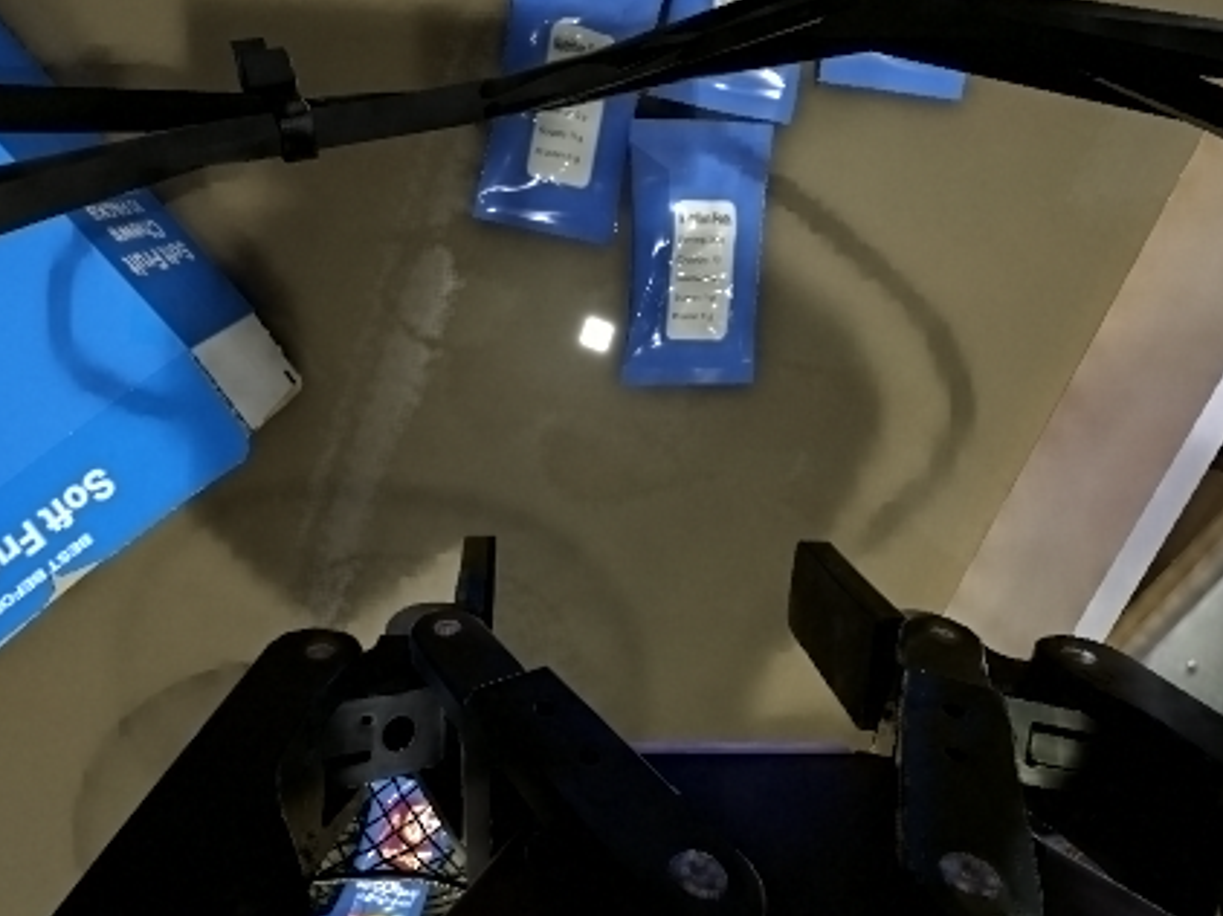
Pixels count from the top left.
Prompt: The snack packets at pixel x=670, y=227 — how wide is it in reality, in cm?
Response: around 4.5 cm

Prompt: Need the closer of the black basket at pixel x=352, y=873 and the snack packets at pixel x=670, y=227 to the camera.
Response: the black basket

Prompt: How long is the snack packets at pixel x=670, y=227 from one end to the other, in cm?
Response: around 9.0 cm

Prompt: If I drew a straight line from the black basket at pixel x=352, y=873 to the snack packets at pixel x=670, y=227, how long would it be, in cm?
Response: around 21.6 cm

